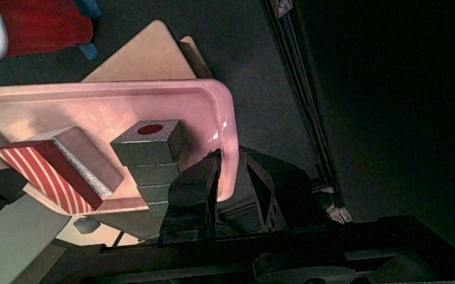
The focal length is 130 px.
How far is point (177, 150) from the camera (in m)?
0.110
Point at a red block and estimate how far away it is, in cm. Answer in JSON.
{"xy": [45, 158], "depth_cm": 9.5}
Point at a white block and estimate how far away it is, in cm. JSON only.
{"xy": [102, 173], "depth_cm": 13.1}
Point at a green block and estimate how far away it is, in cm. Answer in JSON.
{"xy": [161, 135], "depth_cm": 9.6}
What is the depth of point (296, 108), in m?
0.259
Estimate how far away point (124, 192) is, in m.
0.168
